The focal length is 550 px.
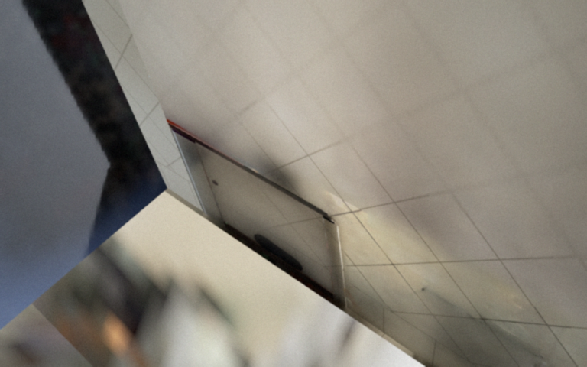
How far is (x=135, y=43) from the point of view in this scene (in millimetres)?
3049

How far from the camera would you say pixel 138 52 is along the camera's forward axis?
3.093 meters

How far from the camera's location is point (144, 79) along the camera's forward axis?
3.294 meters

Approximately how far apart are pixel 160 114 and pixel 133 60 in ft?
1.304

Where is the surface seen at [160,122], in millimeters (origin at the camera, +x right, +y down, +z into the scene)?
(-867, -395, 3572)

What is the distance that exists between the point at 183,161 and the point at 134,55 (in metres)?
0.855

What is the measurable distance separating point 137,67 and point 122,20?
0.337 m

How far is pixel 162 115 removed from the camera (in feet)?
11.355

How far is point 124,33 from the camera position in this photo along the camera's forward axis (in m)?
3.051

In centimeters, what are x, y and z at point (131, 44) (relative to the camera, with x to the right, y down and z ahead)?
(-91.5, -78.2, 309.5)

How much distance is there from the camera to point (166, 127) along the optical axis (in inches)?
139.85

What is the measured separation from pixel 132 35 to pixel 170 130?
716mm

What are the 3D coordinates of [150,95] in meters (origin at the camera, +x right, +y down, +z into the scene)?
(-0.883, -0.544, 3.384)

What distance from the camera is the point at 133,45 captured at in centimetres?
308.2

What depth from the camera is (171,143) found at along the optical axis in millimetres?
3676

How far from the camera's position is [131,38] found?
3.044 meters
